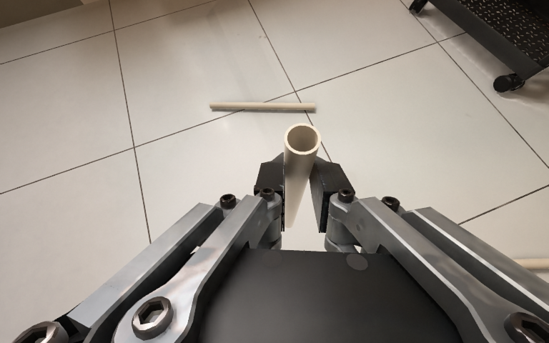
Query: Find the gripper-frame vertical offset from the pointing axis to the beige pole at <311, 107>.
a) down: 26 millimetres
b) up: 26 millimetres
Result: a
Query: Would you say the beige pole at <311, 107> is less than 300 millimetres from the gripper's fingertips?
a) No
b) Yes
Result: a
